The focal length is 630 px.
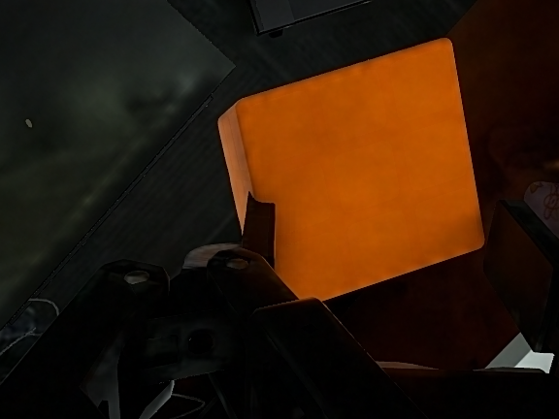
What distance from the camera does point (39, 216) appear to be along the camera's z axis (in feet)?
1.091

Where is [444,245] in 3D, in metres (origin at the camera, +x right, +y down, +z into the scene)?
(0.042, 0.009, 0.163)

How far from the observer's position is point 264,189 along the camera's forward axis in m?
0.154

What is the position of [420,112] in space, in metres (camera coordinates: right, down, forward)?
(0.035, -0.024, 0.158)

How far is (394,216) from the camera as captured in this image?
16.0 centimetres

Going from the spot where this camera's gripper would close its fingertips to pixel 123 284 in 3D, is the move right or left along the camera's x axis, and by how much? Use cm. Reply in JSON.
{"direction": "left", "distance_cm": 5.5}

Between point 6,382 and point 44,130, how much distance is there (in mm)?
262

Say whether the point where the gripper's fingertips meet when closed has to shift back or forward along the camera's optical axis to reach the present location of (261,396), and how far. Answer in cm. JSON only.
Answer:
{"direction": "back", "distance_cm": 7.2}

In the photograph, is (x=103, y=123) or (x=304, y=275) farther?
(x=103, y=123)

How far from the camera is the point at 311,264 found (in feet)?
0.518

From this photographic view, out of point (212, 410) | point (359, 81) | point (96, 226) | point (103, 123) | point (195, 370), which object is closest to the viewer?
point (195, 370)

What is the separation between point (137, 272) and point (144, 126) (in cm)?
22.8

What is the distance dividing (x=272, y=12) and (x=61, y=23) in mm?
684

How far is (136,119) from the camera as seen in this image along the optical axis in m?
0.332

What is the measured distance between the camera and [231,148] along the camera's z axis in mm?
180

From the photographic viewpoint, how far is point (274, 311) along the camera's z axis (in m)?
0.099

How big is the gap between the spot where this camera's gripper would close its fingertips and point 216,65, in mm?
189

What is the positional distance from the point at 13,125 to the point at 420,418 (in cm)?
29.8

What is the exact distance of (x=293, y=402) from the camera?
0.343ft

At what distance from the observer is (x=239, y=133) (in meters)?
0.155

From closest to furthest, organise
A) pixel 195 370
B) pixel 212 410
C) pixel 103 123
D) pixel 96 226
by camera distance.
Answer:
pixel 195 370 → pixel 103 123 → pixel 96 226 → pixel 212 410

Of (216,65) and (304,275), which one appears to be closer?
(304,275)

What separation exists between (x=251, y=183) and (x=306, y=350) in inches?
2.79

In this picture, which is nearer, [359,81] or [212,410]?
[359,81]

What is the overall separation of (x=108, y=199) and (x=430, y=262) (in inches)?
8.56

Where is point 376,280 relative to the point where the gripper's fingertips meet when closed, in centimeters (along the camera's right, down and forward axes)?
(-0.2, 1.5, -1.2)

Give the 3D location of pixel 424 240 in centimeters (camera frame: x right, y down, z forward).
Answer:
(3.7, 0.8, 16.2)
